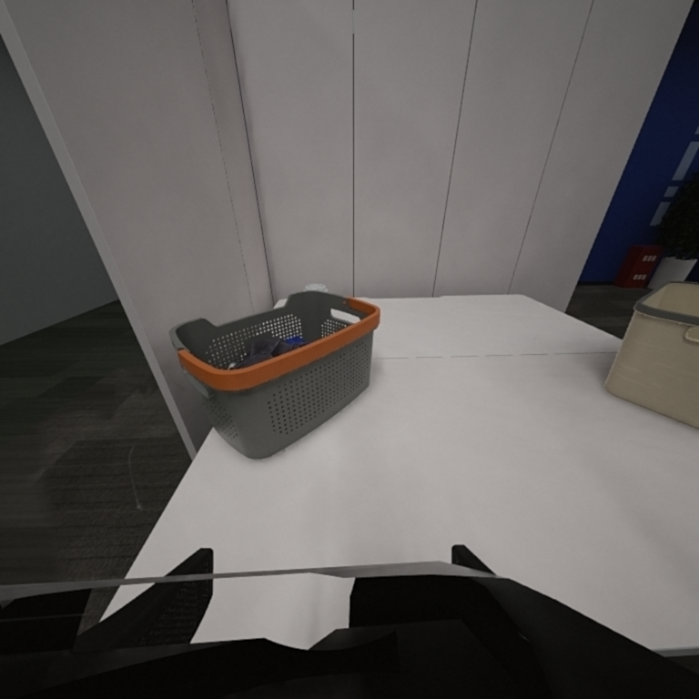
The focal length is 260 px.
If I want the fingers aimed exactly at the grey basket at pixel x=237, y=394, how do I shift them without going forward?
The lateral and vertical move bringing the gripper in line with the grey basket is 15.4 centimetres left and 3.2 centimetres up.

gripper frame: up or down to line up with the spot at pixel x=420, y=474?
In the gripper's own frame, the vertical direction toward the spot at pixel x=420, y=474 is down.

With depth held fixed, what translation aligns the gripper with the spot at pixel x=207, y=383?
Aiming the tool tip at the spot at pixel x=207, y=383 without moving forward requires 19.1 centimetres left and 4.8 centimetres up.

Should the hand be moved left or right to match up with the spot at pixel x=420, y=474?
To bring the tool in line with the spot at pixel x=420, y=474, nudge it right.

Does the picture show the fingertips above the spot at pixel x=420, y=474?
Nope.

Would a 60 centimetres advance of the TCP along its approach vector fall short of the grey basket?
Nope

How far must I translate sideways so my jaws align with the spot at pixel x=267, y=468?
The lateral move that lines the hand up with the spot at pixel x=267, y=468 is 13.2 centimetres left.

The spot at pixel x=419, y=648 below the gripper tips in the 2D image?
Yep.

